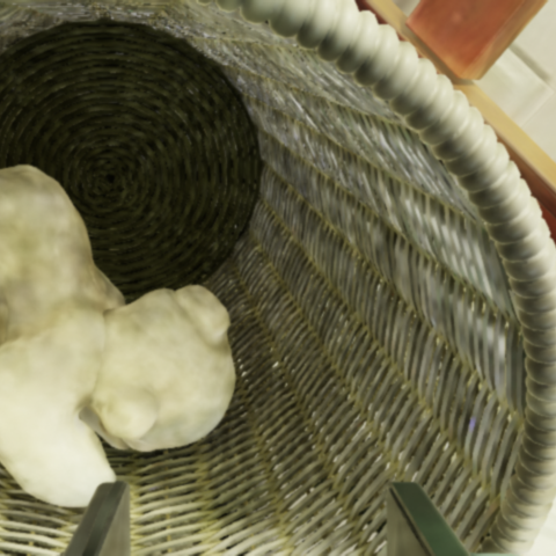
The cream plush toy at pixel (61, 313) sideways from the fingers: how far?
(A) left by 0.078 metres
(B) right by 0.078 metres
A
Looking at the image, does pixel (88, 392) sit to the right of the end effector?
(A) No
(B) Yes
A
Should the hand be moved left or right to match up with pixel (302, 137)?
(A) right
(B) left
A
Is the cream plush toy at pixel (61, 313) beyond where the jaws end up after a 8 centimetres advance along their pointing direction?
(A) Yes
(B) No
A
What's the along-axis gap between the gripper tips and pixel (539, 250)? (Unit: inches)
0.8 inches
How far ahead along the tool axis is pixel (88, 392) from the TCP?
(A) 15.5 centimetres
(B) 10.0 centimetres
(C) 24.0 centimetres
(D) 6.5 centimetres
A
